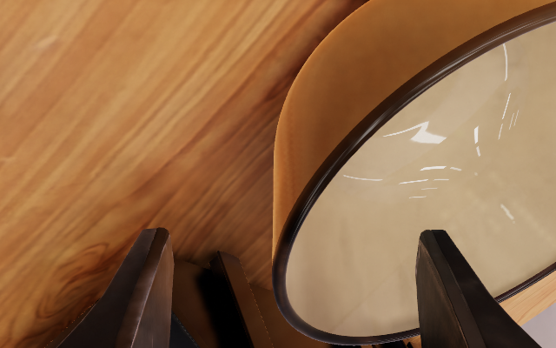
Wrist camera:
Input: My fingers vs point [534, 47]: how far apart, left to right? Tell me briefly.
Output: Roughly 7.7 centimeters to the right.
Input: Is point [402, 310] less than 20 centimeters from the gripper's fingertips? (Y/N)
Output: Y
Input: Where does point [155, 123] sit relative to the end effector, in its frame, along all three axes? Tell me briefly.
Output: The fingertips need to go 4.3 centimeters to the left, 2.0 centimeters up and 4.9 centimeters forward.
Input: What's the depth to point [534, 47]? Tell me briefly.
Output: It's about 19.7 centimeters away.
Input: you need to point at point [534, 47] - up or down in your camera picture? Tell me briefly.
Output: In the picture, up.
